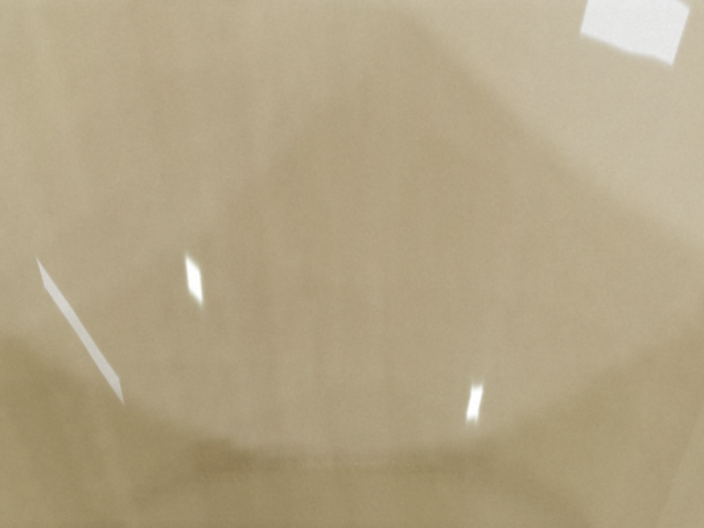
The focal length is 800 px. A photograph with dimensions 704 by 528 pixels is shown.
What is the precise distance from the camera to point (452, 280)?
0.076 metres

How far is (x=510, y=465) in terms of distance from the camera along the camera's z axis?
83mm

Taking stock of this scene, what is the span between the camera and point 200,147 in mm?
71

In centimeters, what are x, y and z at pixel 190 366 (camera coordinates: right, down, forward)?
(-1.6, 1.0, 8.2)

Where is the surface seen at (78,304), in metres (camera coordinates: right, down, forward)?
(-0.025, 0.004, 0.073)

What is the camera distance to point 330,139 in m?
0.071

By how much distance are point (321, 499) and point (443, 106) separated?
0.051 metres

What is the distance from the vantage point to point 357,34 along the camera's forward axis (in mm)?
66

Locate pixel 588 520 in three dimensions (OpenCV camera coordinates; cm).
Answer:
(2.3, 2.5, 7.8)

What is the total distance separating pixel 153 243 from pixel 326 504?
4.0 cm

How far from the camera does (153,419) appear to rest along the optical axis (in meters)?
0.083

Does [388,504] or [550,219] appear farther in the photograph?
[388,504]

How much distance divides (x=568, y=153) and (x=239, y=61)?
0.093 ft

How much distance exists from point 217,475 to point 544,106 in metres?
0.054

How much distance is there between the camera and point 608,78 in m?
0.060

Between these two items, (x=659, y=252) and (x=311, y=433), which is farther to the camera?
(x=311, y=433)

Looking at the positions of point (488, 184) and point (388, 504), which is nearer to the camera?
point (488, 184)

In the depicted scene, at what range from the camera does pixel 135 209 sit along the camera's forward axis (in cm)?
7.1

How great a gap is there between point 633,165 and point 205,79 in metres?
0.036

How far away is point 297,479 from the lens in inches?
3.66

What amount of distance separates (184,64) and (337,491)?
53mm
